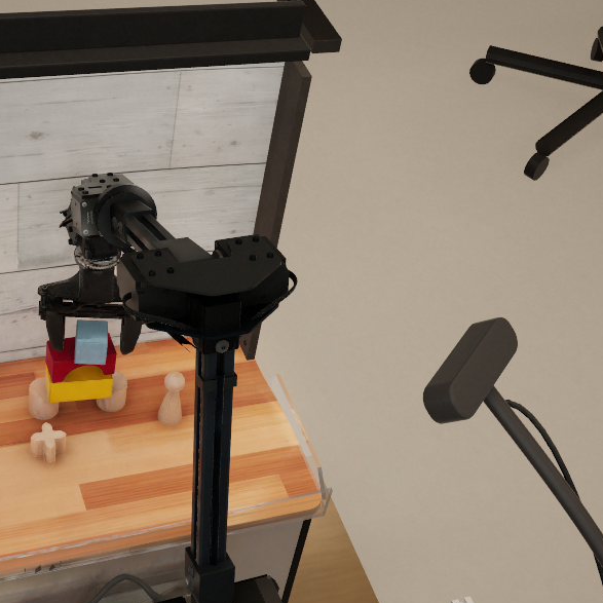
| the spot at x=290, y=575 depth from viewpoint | 1262 millimeters. |
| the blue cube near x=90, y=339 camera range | 1109 millimeters. |
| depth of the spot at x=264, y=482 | 1172 millimeters. |
